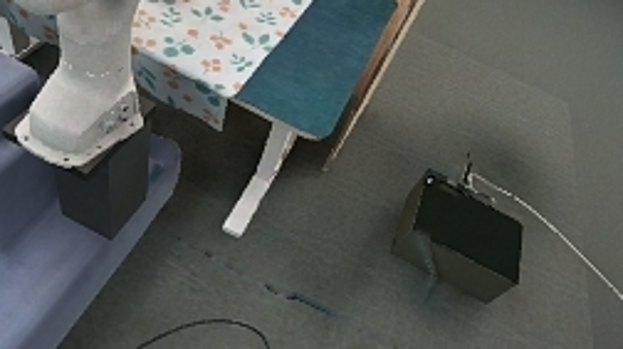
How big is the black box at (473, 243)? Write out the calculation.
Actual size ≈ 46.9 cm
Edges: (403, 207), (518, 267)
Apparent size = √((518 − 403)² + (267 − 207)²) = 130 px
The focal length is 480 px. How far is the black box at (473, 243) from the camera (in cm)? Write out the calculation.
Depth = focal length × actual size / apparent size = 480 × 46.9 / 130 = 173.2 cm
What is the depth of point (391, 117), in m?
2.316
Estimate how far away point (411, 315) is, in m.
1.697
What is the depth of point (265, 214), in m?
1.771
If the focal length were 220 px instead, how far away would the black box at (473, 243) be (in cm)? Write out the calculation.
Depth = focal length × actual size / apparent size = 220 × 46.9 / 130 = 79.4 cm
